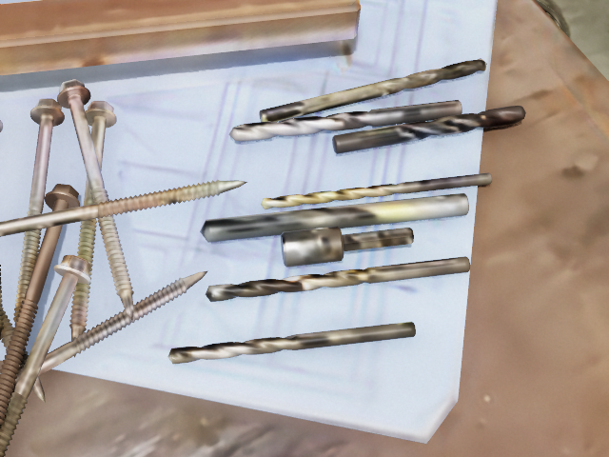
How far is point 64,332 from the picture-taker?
332mm

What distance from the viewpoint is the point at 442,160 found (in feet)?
1.22

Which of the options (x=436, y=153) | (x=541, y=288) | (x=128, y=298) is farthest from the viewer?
(x=436, y=153)

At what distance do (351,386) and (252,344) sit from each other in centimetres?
3.6

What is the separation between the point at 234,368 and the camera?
1.074 ft

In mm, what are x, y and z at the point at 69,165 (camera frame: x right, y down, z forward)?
(-88, -24, 365)

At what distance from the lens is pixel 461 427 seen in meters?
0.32

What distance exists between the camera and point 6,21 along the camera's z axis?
346 millimetres

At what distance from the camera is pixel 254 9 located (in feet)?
1.16

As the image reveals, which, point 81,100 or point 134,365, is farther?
point 81,100

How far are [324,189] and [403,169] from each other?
0.03 metres

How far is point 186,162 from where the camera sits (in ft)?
1.20

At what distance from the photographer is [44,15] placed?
1.140 ft

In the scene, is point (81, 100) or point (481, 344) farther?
point (81, 100)

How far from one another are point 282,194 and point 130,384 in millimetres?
90

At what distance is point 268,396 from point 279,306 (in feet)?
0.11

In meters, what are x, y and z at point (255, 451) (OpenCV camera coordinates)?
(-0.016, 0.073, 0.316)
